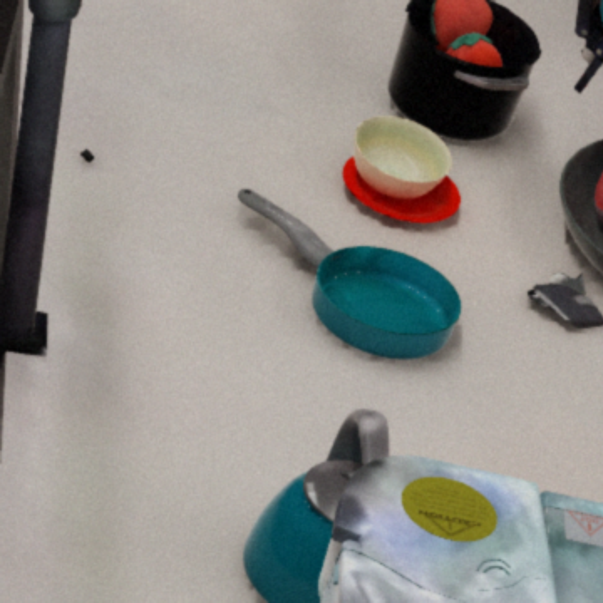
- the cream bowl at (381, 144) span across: 0.08 m
